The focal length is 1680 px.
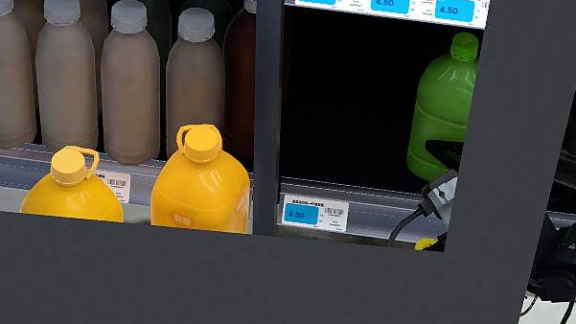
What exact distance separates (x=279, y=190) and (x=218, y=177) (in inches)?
7.73

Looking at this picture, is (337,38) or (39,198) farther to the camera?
(337,38)

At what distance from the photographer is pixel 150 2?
2021mm

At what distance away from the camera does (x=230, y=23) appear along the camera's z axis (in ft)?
6.56

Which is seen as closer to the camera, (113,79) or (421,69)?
(113,79)

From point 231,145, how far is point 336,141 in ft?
0.48

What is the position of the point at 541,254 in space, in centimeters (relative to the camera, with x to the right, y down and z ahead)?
(26.3, 9.6, 174.4)

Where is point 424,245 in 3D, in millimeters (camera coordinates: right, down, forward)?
(156, 96, 1930)

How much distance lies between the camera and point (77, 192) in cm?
188.1

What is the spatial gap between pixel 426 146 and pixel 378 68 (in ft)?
0.76

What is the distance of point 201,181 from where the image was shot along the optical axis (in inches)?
75.31

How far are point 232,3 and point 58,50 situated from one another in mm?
285

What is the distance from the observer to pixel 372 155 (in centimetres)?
215.0

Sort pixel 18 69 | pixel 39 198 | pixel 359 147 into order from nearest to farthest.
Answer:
pixel 39 198, pixel 18 69, pixel 359 147

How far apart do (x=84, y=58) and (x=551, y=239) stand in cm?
60.5

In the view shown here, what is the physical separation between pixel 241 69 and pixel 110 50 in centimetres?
15.8

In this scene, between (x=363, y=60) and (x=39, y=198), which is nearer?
(x=39, y=198)

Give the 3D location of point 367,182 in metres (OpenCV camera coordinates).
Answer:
(0.100, 0.026, 2.118)

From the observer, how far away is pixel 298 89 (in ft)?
7.30

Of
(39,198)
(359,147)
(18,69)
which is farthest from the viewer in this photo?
(359,147)

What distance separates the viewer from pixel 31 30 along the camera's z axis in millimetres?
2070

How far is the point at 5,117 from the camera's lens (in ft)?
6.77

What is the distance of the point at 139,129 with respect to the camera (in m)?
2.05
